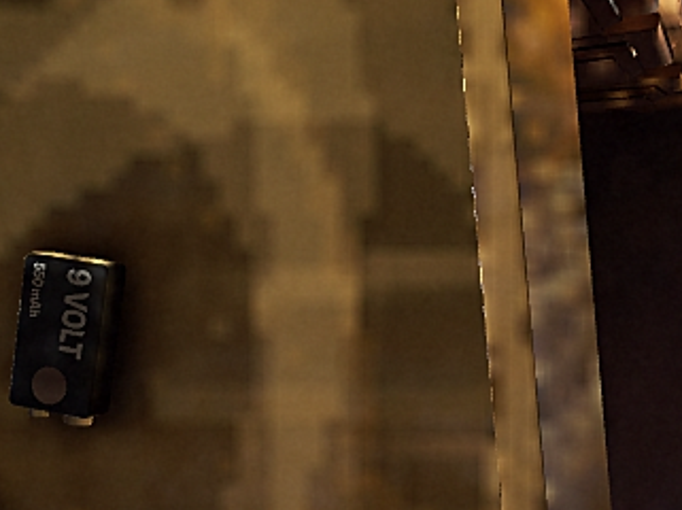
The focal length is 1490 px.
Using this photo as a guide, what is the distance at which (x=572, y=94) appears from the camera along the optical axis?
398 millimetres

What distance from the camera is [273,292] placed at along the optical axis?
0.423 meters

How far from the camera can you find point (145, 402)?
0.433 metres

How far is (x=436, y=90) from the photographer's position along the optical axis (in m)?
0.411

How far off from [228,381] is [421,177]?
80 millimetres

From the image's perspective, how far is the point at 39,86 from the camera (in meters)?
0.441

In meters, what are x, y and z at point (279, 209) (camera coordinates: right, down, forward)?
(-0.017, -0.013, 0.423)

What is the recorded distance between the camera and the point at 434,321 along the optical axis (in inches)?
16.20

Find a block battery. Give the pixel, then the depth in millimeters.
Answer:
(60, 360), 421 millimeters

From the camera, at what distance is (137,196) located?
43.4cm

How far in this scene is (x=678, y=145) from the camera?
0.985 meters

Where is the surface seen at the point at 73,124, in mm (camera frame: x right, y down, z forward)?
(-79, -38, 439)
